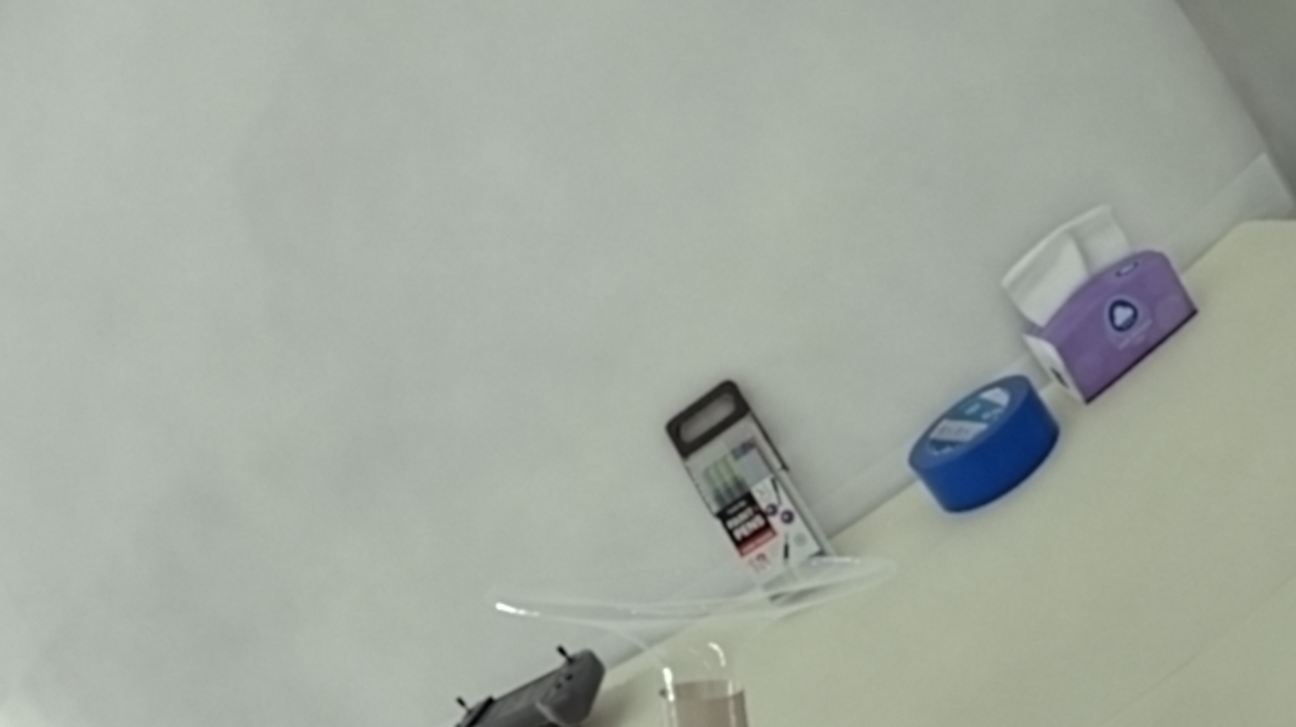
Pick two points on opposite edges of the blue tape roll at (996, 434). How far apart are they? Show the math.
Actual size ≈ 11.3 cm
Edges: (926, 489), (1044, 402)
Size in pixels = √((1044 - 926)² + (489 - 402)²) = 147 px
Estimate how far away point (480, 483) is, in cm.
69.8
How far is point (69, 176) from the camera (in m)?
0.74
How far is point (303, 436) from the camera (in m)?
0.72
